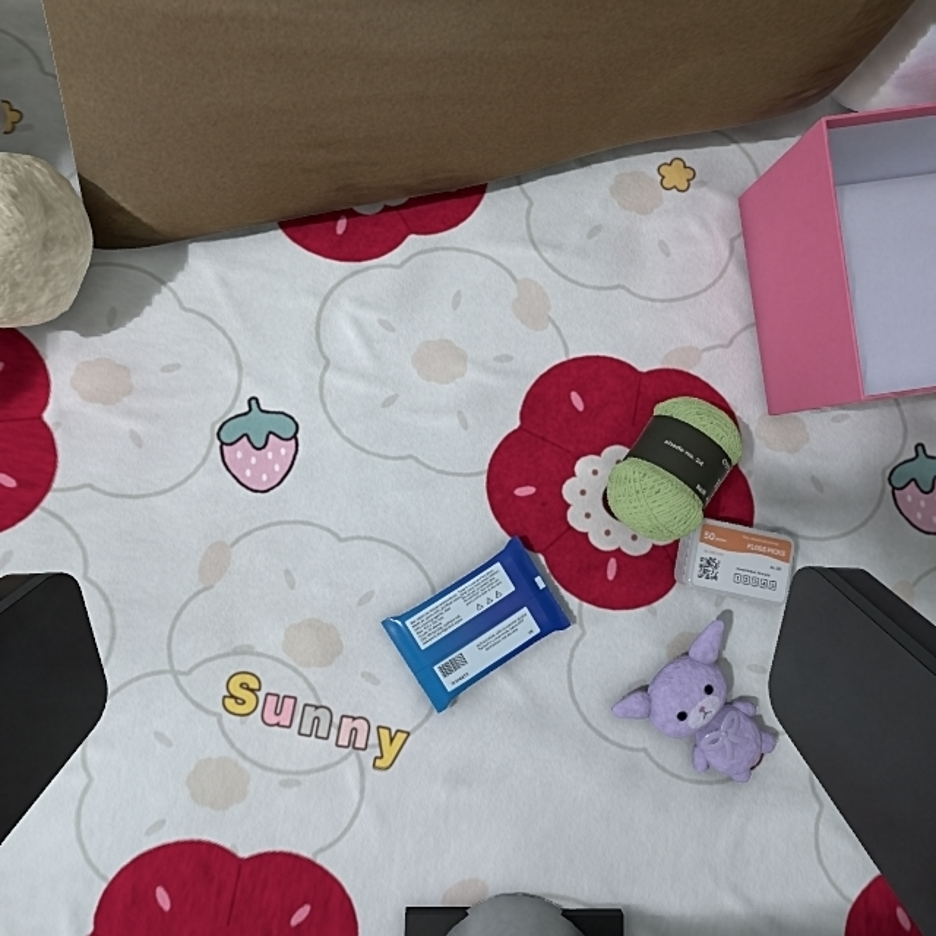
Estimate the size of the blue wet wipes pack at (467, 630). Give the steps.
Actual size ≈ 12.9 cm
Edge pixels: (409, 668), (545, 581)
Size in pixels = √((545 − 409)² + (668 − 581)²) = 161 px
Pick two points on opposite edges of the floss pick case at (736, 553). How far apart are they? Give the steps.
Actual size ≈ 5.7 cm
Edge pixels: (727, 596), (742, 526)
Size in pixels = √((742 − 727)² + (596 − 526)²) = 72 px
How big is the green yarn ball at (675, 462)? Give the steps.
Actual size ≈ 11.5 cm
Edge pixels: (634, 531), (711, 405)
Size in pixels = √((711 − 634)² + (531 − 405)²) = 148 px
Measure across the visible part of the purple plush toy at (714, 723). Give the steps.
Actual size ≈ 10.1 cm
Edge pixels: (665, 665), (751, 766)
Size in pixels = √((751 − 665)² + (766 − 665)²) = 133 px
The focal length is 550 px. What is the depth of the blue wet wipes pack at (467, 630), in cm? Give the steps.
Distance from the camera = focal length × actual size / size in pixels = 550 × 12.9 / 161 = 44.1 cm
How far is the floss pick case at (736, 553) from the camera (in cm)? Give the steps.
Distance from the camera = focal length × actual size / size in pixels = 550 × 5.7 / 72 = 43.5 cm
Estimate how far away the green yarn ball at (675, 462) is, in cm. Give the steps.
Distance from the camera = focal length × actual size / size in pixels = 550 × 11.5 / 148 = 42.7 cm
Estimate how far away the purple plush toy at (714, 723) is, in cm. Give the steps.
Distance from the camera = focal length × actual size / size in pixels = 550 × 10.1 / 133 = 41.8 cm
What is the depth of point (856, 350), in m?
0.378
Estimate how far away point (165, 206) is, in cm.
42.9
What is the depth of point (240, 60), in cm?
35.7
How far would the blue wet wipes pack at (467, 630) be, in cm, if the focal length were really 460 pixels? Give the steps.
Distance from the camera = focal length × actual size / size in pixels = 460 × 12.9 / 161 = 36.9 cm
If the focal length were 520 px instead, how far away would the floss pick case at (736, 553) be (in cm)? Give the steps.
Distance from the camera = focal length × actual size / size in pixels = 520 × 5.7 / 72 = 41.2 cm
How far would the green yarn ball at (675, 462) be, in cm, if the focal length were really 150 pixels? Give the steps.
Distance from the camera = focal length × actual size / size in pixels = 150 × 11.5 / 148 = 11.7 cm
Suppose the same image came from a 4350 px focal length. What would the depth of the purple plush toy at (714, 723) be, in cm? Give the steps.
Distance from the camera = focal length × actual size / size in pixels = 4350 × 10.1 / 133 = 330.3 cm
